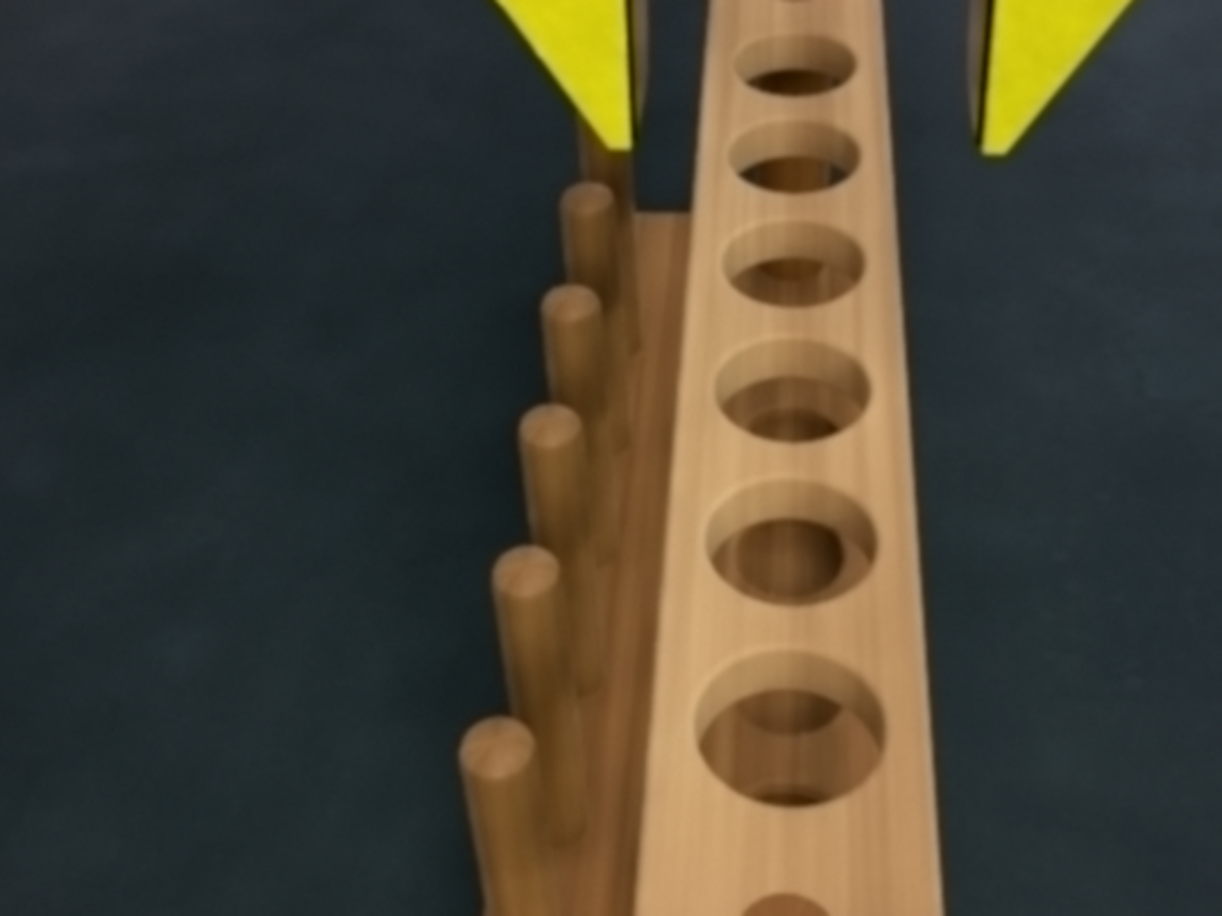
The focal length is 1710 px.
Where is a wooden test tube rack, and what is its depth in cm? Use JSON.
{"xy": [713, 626], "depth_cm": 22.1}
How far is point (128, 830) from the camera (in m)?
0.30
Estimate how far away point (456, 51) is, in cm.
49.7
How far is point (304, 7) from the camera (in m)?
0.52
